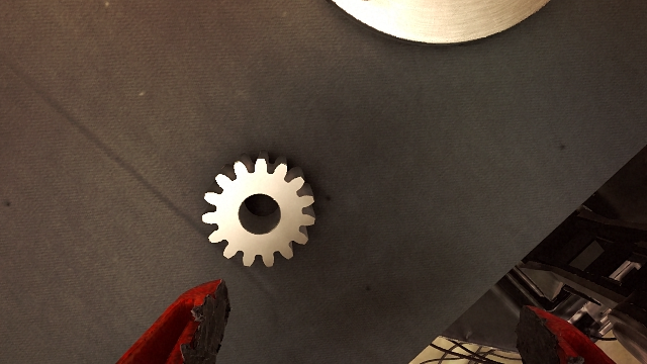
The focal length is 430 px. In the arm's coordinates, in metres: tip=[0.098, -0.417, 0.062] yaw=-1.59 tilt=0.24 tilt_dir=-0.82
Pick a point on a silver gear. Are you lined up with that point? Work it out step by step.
Silver gear: pixel (253, 238)
Where the gripper would land: (330, 215)
Error right in the image ≈ -0.032 m
Error up in the image ≈ -0.003 m
Image right, in the arm's axes = (cos(yaw), sin(yaw)) = (cos(-1.59), sin(-1.59)) = (-0.019, -1.000)
Image up, in the arm's axes = (-sin(yaw), cos(yaw)) = (1.000, -0.019)
Move = error right × image right + error up × image up = -0.032 × (-0.019, -1.000) + (-0.003) × (1.000, -0.019) = (-0.002, 0.032) m
Goal = tip + move = (0.098, -0.417) + (-0.002, 0.032) = (0.096, -0.385) m
Distance to move = √((-0.002)² + 0.032²) = 0.032 m
Lined up (within 0.02 m)? 0.032 ≥ 0.02, so no
